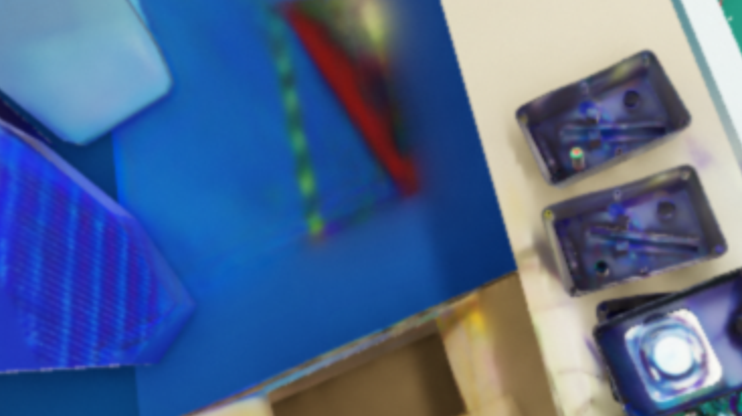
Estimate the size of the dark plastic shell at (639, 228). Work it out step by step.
Real span ≈ 23.8 cm
Edge pixels: (554, 254), (711, 207)
Span in the image = √((711 − 554)² + (254 − 207)²) = 164 px
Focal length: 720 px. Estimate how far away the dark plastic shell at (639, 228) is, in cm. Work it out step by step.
Distance from the camera = focal length × real span / span in the image = 720 × 23.8 / 164 = 104.5 cm
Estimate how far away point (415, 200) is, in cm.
202.6
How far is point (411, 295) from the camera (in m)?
1.957
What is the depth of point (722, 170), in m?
1.115
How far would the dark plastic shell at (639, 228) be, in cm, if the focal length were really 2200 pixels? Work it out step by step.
Distance from the camera = focal length × real span / span in the image = 2200 × 23.8 / 164 = 319.3 cm
